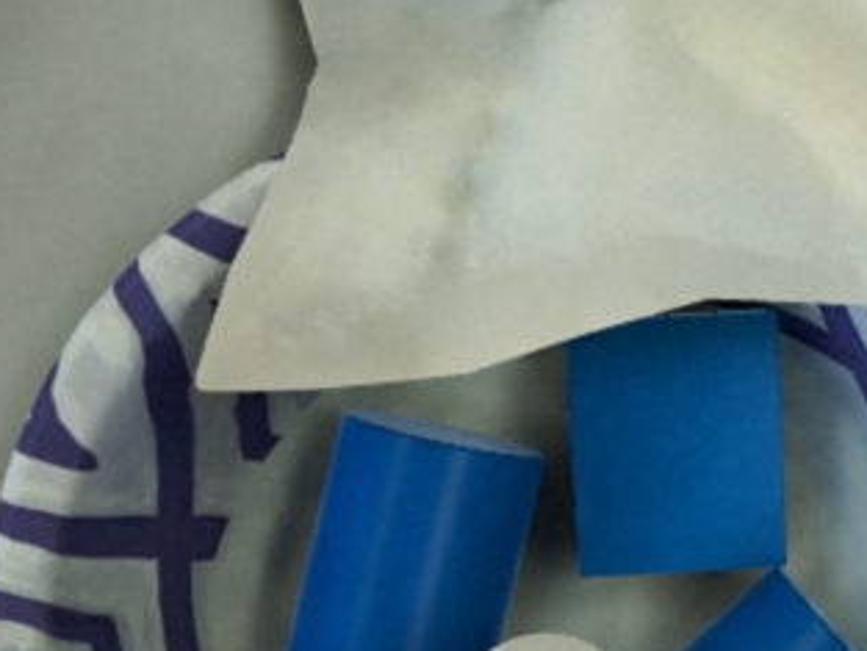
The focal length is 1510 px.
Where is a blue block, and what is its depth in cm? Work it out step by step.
Pixel: (696, 494)
Endpoints: (670, 313), (684, 573)
Span in the image = sqrt((684 - 670)^2 + (573 - 313)^2) = 260 px
True span ≈ 3.7 cm
Distance = focal length * true span / span in the image = 1510 * 3.7 / 260 = 21.5 cm
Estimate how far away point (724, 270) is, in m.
0.185
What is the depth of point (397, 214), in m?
0.185
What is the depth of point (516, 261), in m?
0.184
